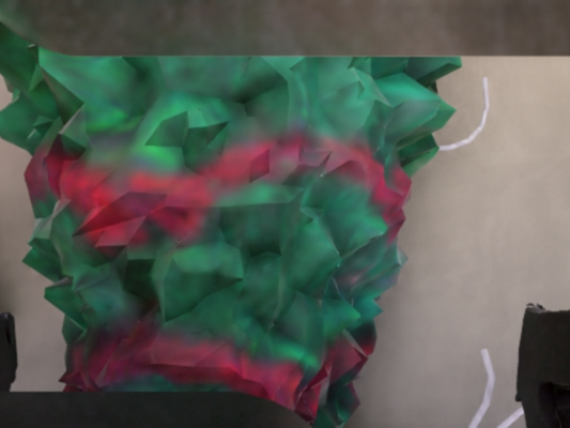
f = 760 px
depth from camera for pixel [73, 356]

123mm

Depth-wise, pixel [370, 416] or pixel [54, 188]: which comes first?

pixel [54, 188]

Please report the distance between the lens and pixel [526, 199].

170mm

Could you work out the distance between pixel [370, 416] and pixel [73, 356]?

67mm

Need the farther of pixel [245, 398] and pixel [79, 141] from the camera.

pixel [79, 141]

